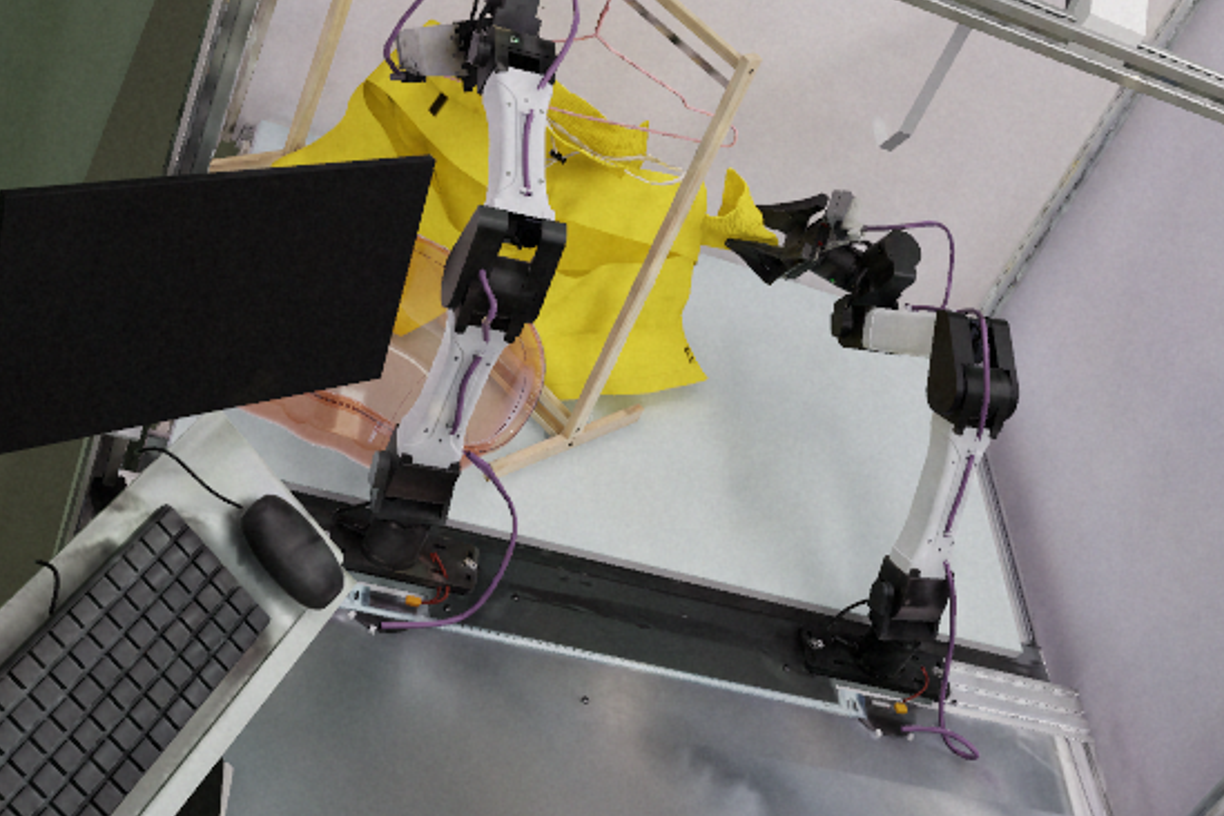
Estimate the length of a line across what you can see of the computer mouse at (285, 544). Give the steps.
True span: about 10.1 cm
Endpoints: (247, 506), (336, 595)
Apparent span = sqrt((336 - 247)^2 + (595 - 506)^2) = 126 px
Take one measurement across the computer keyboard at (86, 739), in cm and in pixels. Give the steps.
True span: about 12.3 cm
Endpoints: (6, 659), (133, 786)
Apparent span = sqrt((133 - 6)^2 + (786 - 659)^2) = 180 px
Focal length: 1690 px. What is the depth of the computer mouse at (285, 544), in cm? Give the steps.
Depth = focal length * true span / apparent span = 1690 * 10.1 / 126 = 135.5 cm
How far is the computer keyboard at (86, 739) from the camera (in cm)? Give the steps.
Depth = focal length * true span / apparent span = 1690 * 12.3 / 180 = 115.5 cm
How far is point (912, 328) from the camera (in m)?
2.073
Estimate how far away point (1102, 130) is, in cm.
255.0
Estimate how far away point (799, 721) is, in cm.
198.2
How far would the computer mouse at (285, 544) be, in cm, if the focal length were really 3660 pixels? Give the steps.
Depth = focal length * true span / apparent span = 3660 * 10.1 / 126 = 293.4 cm
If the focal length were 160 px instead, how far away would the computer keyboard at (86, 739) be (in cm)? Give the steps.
Depth = focal length * true span / apparent span = 160 * 12.3 / 180 = 10.9 cm
